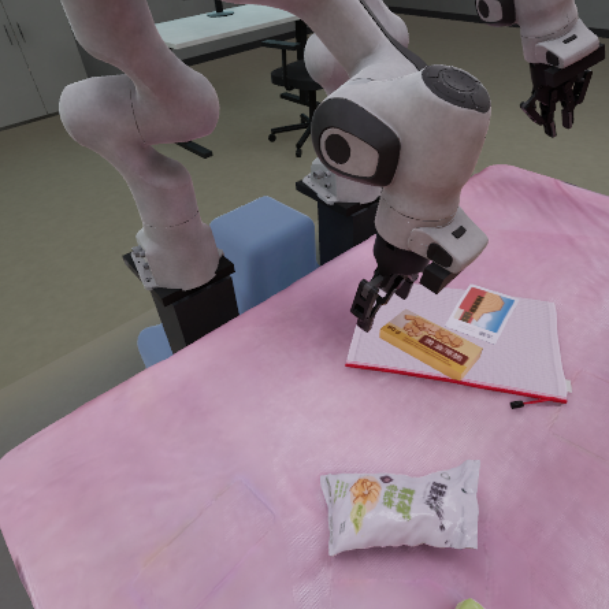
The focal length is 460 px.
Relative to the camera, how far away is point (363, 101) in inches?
18.19

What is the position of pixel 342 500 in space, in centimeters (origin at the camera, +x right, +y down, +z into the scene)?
(4.8, 24.7, 57.6)

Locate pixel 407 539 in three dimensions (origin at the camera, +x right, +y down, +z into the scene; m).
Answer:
(0.119, 0.272, 0.529)

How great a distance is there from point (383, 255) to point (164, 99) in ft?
1.397

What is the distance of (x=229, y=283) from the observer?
0.998 meters

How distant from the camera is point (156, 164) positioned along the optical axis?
0.814 meters

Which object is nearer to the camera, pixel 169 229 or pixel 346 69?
pixel 346 69

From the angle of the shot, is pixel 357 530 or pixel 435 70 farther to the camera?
pixel 357 530

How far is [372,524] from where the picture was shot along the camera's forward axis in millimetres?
532

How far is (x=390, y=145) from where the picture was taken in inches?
18.01

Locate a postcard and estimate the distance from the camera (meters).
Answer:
(482, 307), 0.865 meters

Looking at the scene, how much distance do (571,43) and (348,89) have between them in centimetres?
54.4

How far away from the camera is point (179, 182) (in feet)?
2.713

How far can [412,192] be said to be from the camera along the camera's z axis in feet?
1.596

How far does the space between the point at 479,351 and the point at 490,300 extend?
0.162m

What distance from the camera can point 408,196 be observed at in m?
0.493

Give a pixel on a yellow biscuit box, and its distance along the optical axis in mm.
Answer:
[441,349], 764 mm

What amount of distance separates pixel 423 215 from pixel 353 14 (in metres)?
0.237

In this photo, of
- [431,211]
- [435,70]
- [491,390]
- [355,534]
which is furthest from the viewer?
[491,390]
